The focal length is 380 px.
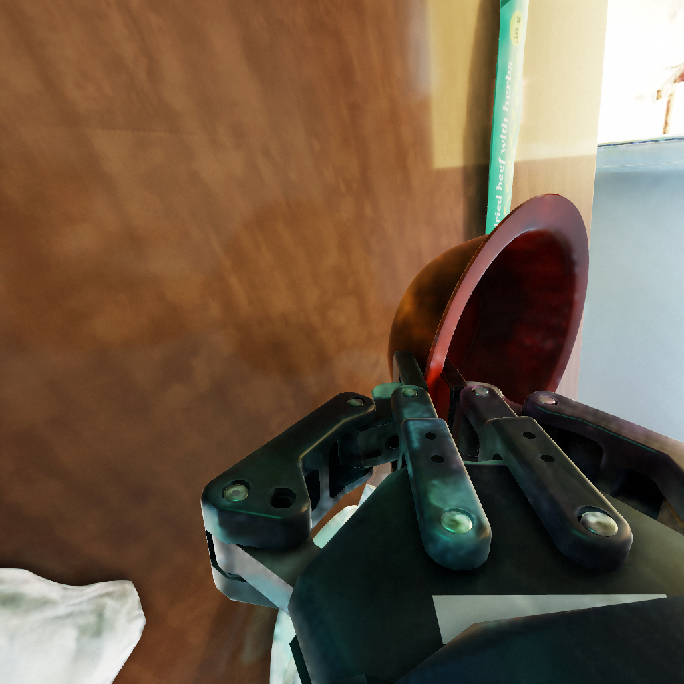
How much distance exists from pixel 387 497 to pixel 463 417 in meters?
0.052

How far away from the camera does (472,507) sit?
2.82 inches

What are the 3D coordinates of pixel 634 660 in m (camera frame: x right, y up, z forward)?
(0.025, -0.027, 0.032)

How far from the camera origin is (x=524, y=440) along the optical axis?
0.092 metres

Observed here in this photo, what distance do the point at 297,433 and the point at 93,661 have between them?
0.169 metres

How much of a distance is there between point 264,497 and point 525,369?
20.2cm

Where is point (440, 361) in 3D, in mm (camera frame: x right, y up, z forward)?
(36, -7, 141)

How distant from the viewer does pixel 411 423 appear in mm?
99

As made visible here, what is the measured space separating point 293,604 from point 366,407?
5.7 cm

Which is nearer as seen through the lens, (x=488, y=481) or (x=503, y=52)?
(x=488, y=481)

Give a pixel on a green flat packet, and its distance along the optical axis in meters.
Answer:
(509,135), 0.268 meters

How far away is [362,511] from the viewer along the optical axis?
0.270 ft

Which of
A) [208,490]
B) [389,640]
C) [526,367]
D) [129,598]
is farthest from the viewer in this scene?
[526,367]

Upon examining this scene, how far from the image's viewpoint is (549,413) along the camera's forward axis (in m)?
0.112

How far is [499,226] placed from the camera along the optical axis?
138mm

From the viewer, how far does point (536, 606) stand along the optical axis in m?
0.060

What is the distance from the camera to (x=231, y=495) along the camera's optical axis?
0.080 metres

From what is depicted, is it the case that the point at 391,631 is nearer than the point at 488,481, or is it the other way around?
the point at 391,631
